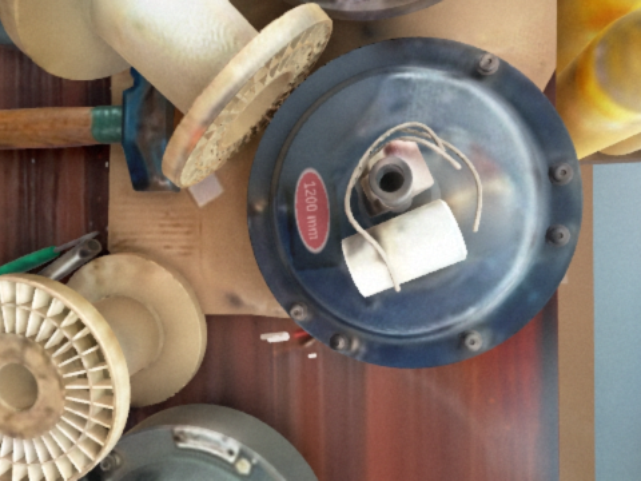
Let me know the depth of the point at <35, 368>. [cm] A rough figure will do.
Roughly 20 centimetres
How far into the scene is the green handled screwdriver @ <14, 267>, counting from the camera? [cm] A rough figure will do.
Roughly 32 centimetres
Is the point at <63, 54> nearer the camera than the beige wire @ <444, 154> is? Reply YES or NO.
NO
